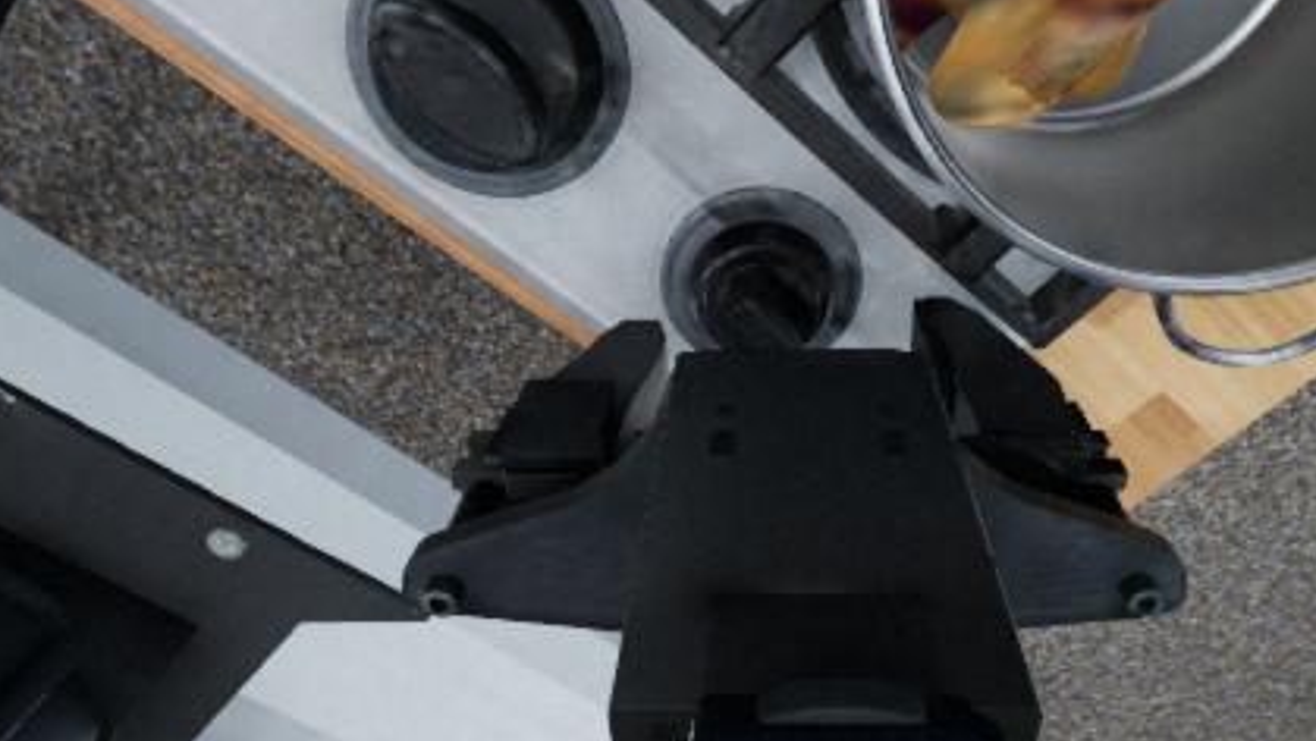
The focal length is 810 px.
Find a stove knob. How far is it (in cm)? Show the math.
Location: (761, 293)
Opposite edges: (687, 284), (835, 284)
Apparent size = 835 - 687 = 148 px
True size ≈ 3.4 cm
Depth = focal length * true size / apparent size = 810 * 3.4 / 148 = 18.6 cm
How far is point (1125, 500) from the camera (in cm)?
24.6
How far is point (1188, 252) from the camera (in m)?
0.110
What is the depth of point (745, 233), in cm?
18.4
